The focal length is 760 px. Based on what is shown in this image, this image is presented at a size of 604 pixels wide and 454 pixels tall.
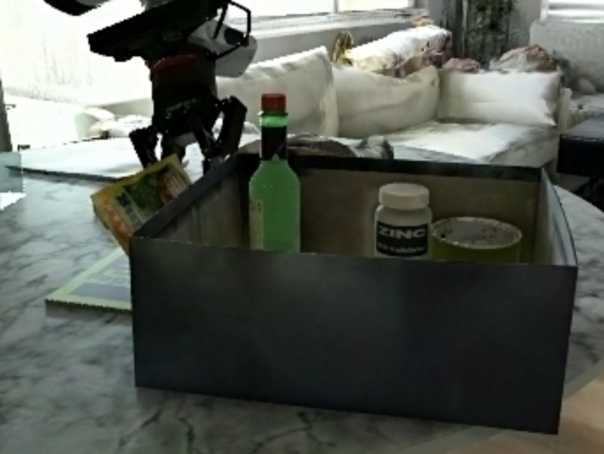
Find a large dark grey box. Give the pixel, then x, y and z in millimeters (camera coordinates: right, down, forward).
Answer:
(493, 331), at (125, 68, 496)

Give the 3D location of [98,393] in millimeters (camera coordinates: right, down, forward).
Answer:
(-149, 121, 560)

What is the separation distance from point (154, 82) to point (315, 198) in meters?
0.229

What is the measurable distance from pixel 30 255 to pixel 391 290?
0.486 metres

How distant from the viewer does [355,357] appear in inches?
20.45

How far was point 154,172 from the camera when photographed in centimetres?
78.0

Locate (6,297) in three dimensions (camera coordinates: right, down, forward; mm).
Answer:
(-280, 67, 723)

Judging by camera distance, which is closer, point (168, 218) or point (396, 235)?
point (168, 218)

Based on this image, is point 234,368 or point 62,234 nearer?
point 234,368

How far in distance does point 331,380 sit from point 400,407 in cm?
5.0

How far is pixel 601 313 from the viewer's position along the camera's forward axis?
0.686m

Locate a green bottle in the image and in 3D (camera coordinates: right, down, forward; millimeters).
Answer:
(279,200), at (-21, -25, 714)

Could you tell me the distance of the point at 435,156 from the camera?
1272 millimetres

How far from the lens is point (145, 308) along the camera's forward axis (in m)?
0.546

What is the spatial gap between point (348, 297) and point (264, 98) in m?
0.263

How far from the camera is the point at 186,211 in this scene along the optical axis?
2.118 ft

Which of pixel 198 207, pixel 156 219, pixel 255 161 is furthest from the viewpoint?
pixel 255 161

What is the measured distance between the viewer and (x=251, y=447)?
496 millimetres

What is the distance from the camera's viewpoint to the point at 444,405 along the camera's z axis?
1.700 feet
